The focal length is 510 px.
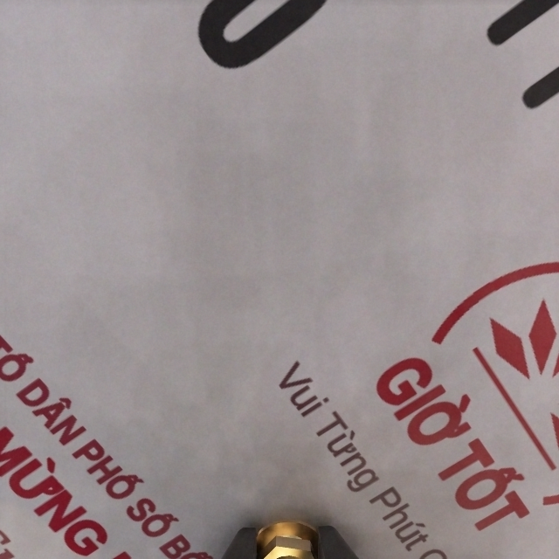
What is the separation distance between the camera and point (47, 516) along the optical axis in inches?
3.86

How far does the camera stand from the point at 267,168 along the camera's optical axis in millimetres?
82

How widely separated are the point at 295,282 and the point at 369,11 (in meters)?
0.04

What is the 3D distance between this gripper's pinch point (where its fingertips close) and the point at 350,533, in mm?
13

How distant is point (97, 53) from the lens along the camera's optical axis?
0.08m

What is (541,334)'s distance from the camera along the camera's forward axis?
0.09m

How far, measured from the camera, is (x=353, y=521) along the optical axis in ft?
0.33

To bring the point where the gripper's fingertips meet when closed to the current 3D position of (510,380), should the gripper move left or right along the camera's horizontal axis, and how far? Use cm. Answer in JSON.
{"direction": "right", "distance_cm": 4.0}

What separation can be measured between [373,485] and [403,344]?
1.13 inches

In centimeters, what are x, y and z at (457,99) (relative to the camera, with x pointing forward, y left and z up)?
(8.0, -2.8, 2.8)

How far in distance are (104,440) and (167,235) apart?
1.59 inches

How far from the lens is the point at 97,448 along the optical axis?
95 mm

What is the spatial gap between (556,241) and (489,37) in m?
0.04

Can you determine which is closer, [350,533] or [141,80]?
[141,80]

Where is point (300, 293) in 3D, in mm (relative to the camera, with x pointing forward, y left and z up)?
(88, -4, -2)

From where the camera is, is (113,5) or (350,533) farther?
(350,533)

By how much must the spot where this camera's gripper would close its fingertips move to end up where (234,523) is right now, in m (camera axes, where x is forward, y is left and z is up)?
(-0.001, 0.010, 0.007)

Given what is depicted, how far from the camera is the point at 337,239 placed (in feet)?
0.28

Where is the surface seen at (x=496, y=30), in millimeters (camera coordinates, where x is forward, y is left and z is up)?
(78, -33, 38)

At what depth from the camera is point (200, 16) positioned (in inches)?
3.02

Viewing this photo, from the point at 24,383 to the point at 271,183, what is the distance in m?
0.06

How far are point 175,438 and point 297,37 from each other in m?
0.07

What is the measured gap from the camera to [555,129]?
0.08m
